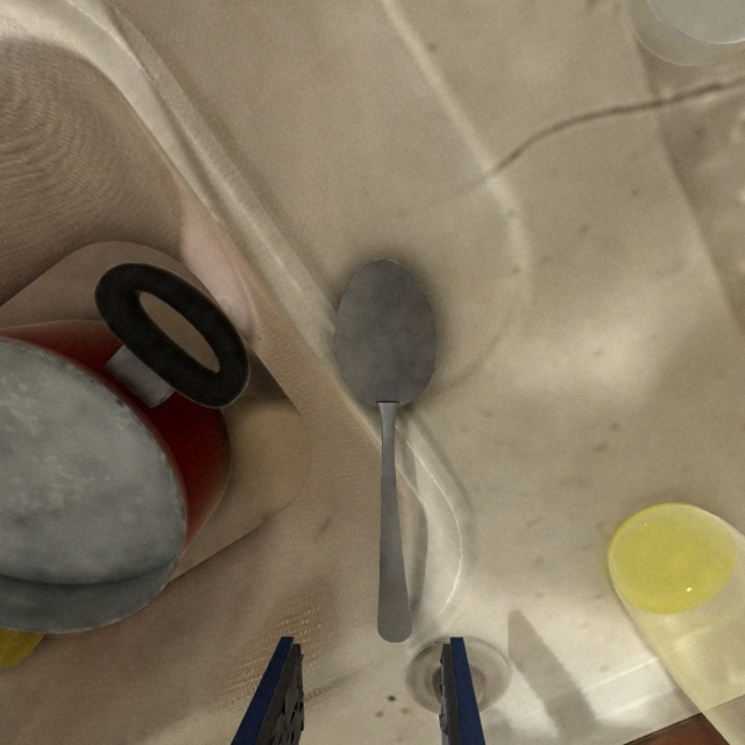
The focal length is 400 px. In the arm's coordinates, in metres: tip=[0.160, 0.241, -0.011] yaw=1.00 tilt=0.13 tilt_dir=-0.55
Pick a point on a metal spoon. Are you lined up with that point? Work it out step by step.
Metal spoon: at (394, 328)
Going straight down, the gripper lands at: (387, 530)
Gap right in the picture ≈ 0.003 m
Gap up in the picture ≈ 0.086 m
Picture right, in the arm's axes = (cos(yaw), sin(yaw)) = (cos(1.00), sin(1.00)) = (0.540, 0.841)
Picture up, in the arm's axes = (-sin(yaw), cos(yaw)) = (-0.841, 0.540)
Move = gap right × picture right + gap up × picture up = 0.003 × (0.540, 0.841) + 0.086 × (-0.841, 0.540) = (-0.071, 0.049) m
Goal = tip + move = (0.160, 0.241) + (-0.071, 0.049) = (0.089, 0.290) m
Length of the move = √((-0.071)² + 0.049²) = 0.086 m
Lined up (within 0.02 m)? 0.086 ≥ 0.02, so no
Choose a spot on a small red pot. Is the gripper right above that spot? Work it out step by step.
Small red pot: at (57, 530)
Going straight down, the gripper lands at: (387, 530)
Gap right in the picture ≈ -0.212 m
Gap up in the picture ≈ -0.052 m
Picture right, in the arm's axes = (cos(yaw), sin(yaw)) = (cos(1.00), sin(1.00)) = (0.540, 0.841)
Picture up, in the arm's axes = (-sin(yaw), cos(yaw)) = (-0.841, 0.540)
Move = gap right × picture right + gap up × picture up = -0.212 × (0.540, 0.841) + (-0.052) × (-0.841, 0.540) = (-0.071, -0.206) m
Goal = tip + move = (0.160, 0.241) + (-0.071, -0.206) = (0.089, 0.035) m
Length of the move = √((-0.071)² + (-0.206)²) = 0.218 m
Lined up (within 0.02 m)? 0.218 ≥ 0.02, so no
